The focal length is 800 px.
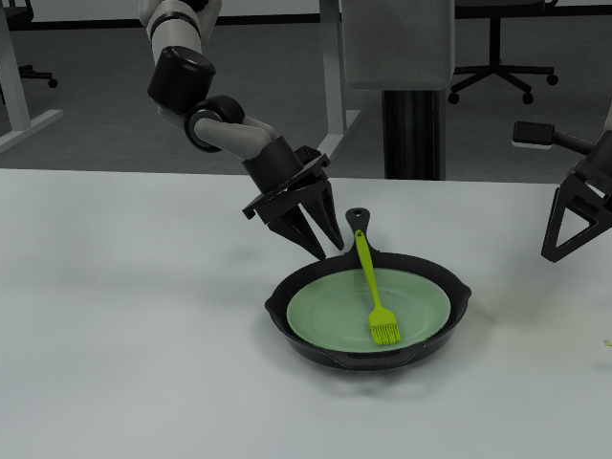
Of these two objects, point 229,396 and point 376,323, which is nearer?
point 229,396

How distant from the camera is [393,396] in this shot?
30.60 inches

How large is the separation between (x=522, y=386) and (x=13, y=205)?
89.3 cm

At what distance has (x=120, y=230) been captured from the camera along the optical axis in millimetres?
1185

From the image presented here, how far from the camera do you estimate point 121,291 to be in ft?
3.334

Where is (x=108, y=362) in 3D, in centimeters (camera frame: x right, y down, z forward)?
(-21.4, 14.5, 87.2)

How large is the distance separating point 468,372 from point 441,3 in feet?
2.035

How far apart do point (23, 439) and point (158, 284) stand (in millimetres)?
300

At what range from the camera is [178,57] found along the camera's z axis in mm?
874

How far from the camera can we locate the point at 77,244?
115.4cm

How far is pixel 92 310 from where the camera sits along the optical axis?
3.210 ft

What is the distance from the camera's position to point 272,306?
89.4 centimetres

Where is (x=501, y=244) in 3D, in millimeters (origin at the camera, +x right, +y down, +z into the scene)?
(256, 19, 1046)

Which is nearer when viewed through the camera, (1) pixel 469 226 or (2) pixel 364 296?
(2) pixel 364 296

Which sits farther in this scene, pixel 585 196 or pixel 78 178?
pixel 78 178

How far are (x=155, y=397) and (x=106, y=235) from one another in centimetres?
42.2

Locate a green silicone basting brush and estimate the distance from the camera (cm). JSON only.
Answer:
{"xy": [384, 322], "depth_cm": 86.3}

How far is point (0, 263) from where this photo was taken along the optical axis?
1118 mm

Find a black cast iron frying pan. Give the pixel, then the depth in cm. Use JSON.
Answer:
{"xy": [410, 264], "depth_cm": 96.1}
